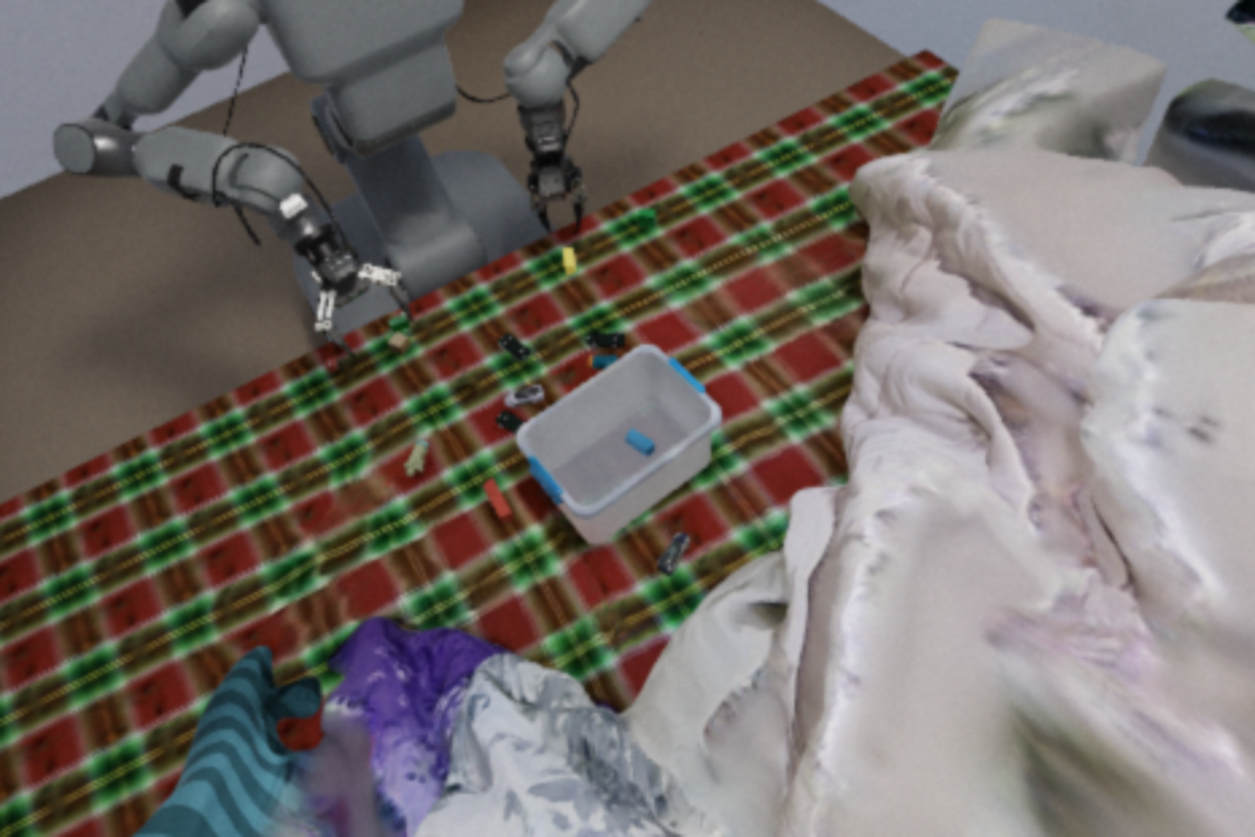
What distance is the grey floral pillow at (513, 765) from the camera at (cm)? No need to be exact. Write numbers in words.
one hundred five centimetres
Quick one: depth of the beige pillow at (696, 663) (cm)? No need to be exact. Write numbers in words.
one hundred five centimetres
Teleop here, how wide is the white plastic bin so I can set the jaws (cm)? No need to be exact. Write numbers in words.
twenty-seven centimetres
